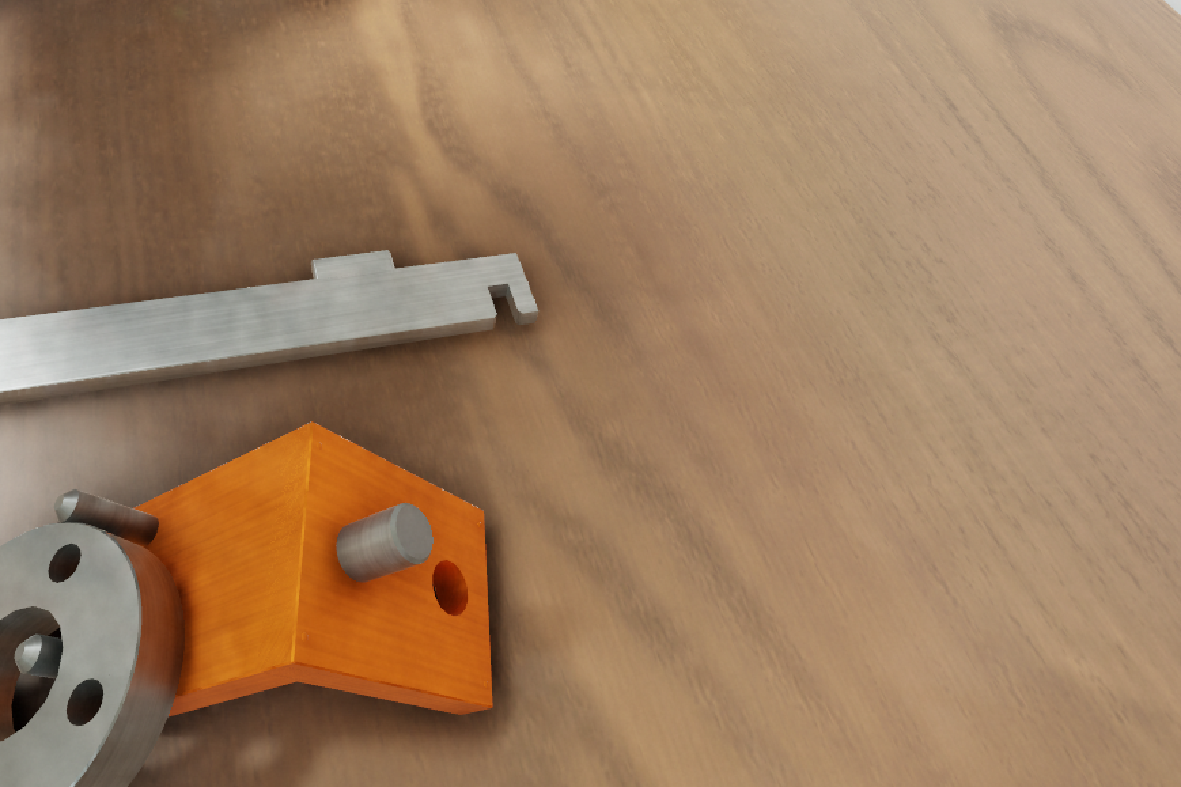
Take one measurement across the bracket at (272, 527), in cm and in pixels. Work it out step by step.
Actual size: about 4.1 cm
Edges: (272, 440), (273, 687)
Size in the image = sqrt((273 - 272)^2 + (687 - 440)^2) = 247 px
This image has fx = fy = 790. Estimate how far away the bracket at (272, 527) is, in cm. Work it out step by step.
Distance = focal length * actual size / size in the image = 790 * 4.1 / 247 = 13.1 cm
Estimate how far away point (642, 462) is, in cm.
18.5
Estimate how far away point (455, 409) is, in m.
0.186
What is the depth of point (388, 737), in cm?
14.6
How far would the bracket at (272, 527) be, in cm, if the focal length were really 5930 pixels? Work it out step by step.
Distance = focal length * actual size / size in the image = 5930 * 4.1 / 247 = 98.4 cm
